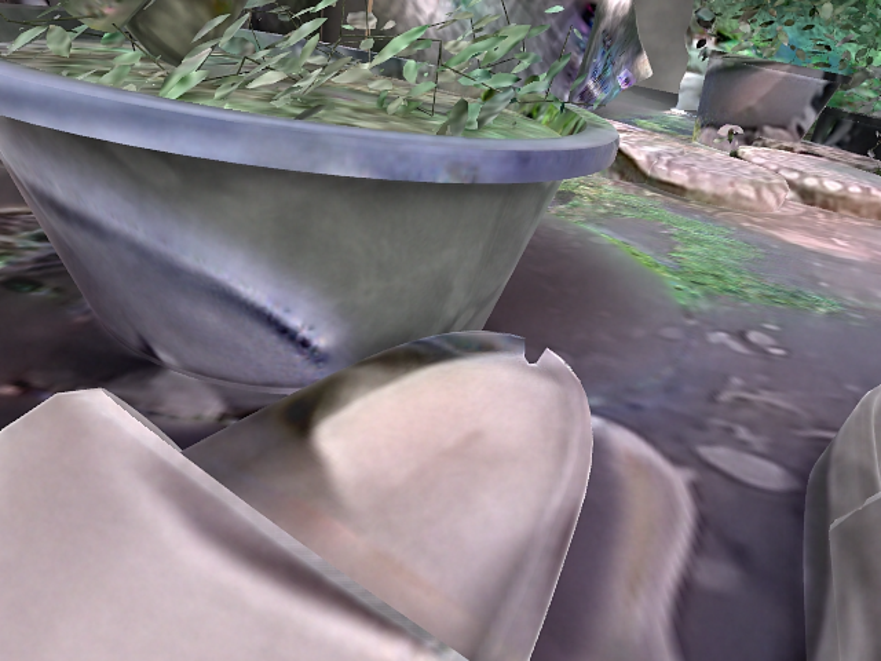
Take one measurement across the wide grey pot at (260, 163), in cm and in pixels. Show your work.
Physical span ≈ 19.3 cm
Opposite edges: (23, 197), (553, 197)
Span in the image = 553 − 23 = 530 px
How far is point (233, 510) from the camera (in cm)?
6.5
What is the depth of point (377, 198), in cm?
16.8
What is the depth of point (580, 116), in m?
0.27
